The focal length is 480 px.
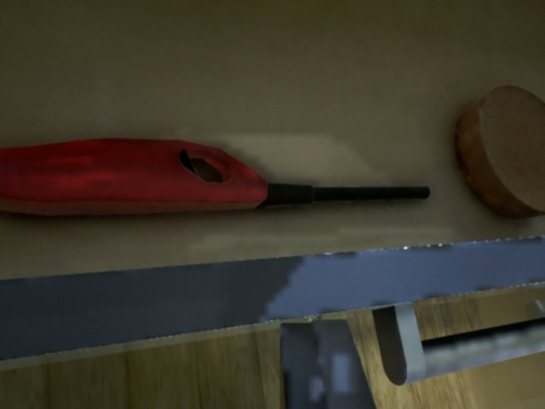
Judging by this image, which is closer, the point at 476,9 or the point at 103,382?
the point at 476,9

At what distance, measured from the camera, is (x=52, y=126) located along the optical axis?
0.264 m

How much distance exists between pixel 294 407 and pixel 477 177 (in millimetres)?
350

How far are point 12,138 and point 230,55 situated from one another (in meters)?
0.148

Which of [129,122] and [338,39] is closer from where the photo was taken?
[129,122]

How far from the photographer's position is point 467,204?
383 millimetres

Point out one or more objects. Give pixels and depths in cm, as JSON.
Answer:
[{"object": "cork lid", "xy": [515, 156], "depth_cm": 37.7}, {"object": "red long lighter", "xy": [57, 175], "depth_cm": 22.7}]

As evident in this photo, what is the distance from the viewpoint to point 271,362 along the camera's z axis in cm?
105.3

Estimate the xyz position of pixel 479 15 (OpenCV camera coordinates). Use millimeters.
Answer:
(201, -183, 469)

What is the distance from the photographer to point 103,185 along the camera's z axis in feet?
0.776

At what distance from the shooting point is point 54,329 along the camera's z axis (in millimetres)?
125

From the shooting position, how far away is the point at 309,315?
15.7 cm

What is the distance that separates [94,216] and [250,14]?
0.186 meters

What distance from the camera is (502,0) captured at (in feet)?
1.624

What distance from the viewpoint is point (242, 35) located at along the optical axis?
1.111 ft

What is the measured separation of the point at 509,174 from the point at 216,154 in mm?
229

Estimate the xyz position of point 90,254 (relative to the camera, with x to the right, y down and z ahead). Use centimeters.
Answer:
(-9.5, 2.6, 25.2)

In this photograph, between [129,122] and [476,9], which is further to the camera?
[476,9]
